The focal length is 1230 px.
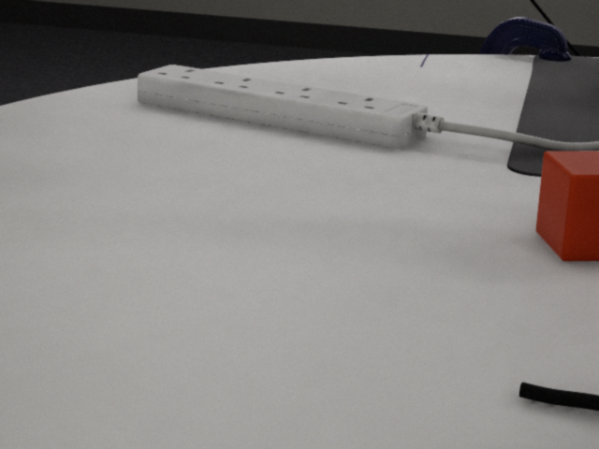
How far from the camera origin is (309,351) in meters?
0.557

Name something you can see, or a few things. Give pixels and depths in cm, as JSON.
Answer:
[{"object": "white power strip", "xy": [335, 108], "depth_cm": 89.9}, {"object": "blue clamp", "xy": [517, 29], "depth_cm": 122.0}]

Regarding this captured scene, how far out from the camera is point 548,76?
1130 millimetres

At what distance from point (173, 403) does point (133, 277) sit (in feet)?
0.464

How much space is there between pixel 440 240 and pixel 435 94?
37.4cm

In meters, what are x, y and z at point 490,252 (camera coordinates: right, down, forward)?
(0.107, 0.015, 0.689)

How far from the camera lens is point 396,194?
30.85 inches

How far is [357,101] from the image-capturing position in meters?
0.917

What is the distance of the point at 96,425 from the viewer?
0.486 metres

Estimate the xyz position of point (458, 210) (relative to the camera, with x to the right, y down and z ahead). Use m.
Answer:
(0.098, -0.009, 0.758)

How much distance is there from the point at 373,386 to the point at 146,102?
0.509 meters

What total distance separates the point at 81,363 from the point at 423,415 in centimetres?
15.1

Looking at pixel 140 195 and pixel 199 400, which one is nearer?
pixel 199 400

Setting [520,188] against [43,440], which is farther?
[520,188]

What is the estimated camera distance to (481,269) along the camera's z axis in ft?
2.172

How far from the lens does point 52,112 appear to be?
0.949 metres

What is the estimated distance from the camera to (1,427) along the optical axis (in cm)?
48.2
